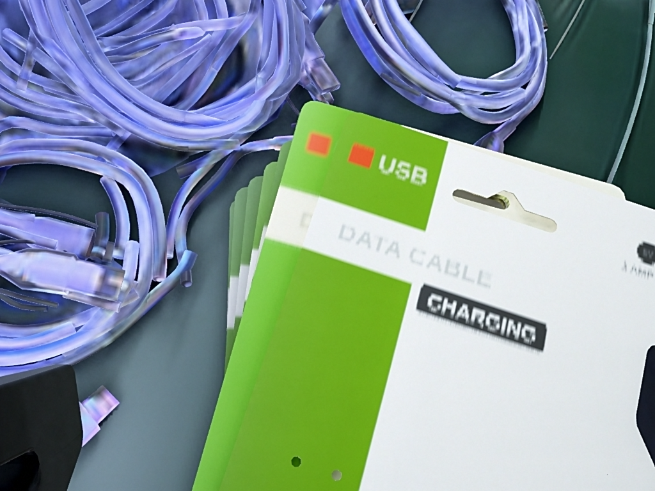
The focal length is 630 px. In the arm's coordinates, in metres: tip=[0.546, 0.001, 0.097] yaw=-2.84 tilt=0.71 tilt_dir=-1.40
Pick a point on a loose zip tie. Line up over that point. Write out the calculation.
Loose zip tie: pixel (649, 25)
Where the gripper would land: (321, 430)
Offset right in the picture ≈ 0.130 m
Offset up in the picture ≈ 0.156 m
Picture right, in the arm's axes = (cos(yaw), sin(yaw)) = (cos(-2.84), sin(-2.84)) = (-0.955, -0.297)
Picture up, in the arm's axes = (-sin(yaw), cos(yaw)) = (0.297, -0.955)
Move = offset right * picture right + offset up * picture up = 0.130 * (-0.955, -0.297) + 0.156 * (0.297, -0.955) = (-0.078, -0.188) m
Goal = tip + move = (0.546, 0.001) + (-0.078, -0.188) = (0.468, -0.187) m
Distance to move = sqrt((-0.078)^2 + (-0.188)^2) = 0.204 m
Lined up already (within 0.02 m)? 0.204 >= 0.02, so no
